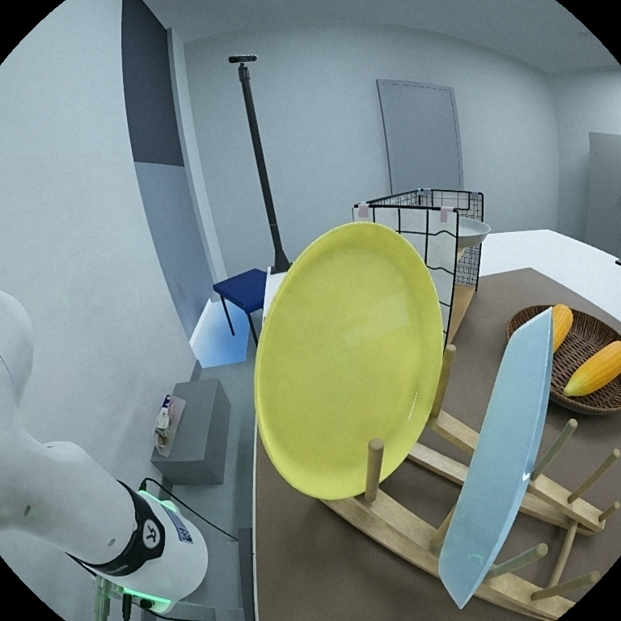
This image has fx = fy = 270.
**For this image, determine the depth of the stool seat at pixel (x=249, y=295). A rough figure will do.**
approx. 159 cm

**Determine the additional camera distance of the grey box at pixel (x=200, y=422) over the light blue plate at pixel (x=501, y=472). A rough figure will do.**
approx. 96 cm

**Estimate how far the surface at (x=59, y=443) lies from the wooden dish rack at pixel (x=546, y=504) in the physical scene. A rough figure will do.**
approx. 47 cm

**Which object has the greater depth, the yellow corn at pixel (x=585, y=382) or the wooden dish rack at pixel (x=546, y=504)?**
the yellow corn

**Say the depth of the yellow plate at pixel (x=378, y=316). A rough figure will do.**
approx. 19 cm

